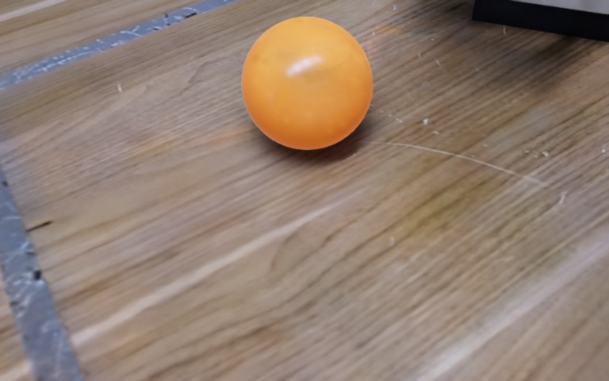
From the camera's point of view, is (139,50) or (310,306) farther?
(139,50)

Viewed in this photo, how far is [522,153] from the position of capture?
1.103 ft

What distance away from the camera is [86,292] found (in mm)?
285

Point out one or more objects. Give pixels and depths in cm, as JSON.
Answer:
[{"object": "orange ball", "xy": [288, 94], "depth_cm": 29.7}]

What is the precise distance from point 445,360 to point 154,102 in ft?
0.842

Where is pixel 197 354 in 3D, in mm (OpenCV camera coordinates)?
(-49, 75, 258)

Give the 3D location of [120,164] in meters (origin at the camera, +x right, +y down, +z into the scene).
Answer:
(-0.114, -0.016, 0.350)

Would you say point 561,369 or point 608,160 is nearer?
point 561,369

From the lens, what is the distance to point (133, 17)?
0.474 meters

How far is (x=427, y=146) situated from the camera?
0.345 meters

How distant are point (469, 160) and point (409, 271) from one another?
0.295 feet

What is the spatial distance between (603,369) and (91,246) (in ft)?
0.839

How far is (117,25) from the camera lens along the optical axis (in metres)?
0.466

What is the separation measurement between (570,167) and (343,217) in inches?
5.35

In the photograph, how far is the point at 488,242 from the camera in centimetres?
29.3

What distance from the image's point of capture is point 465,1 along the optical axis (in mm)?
461

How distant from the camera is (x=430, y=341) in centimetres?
25.6

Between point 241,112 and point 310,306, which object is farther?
point 241,112
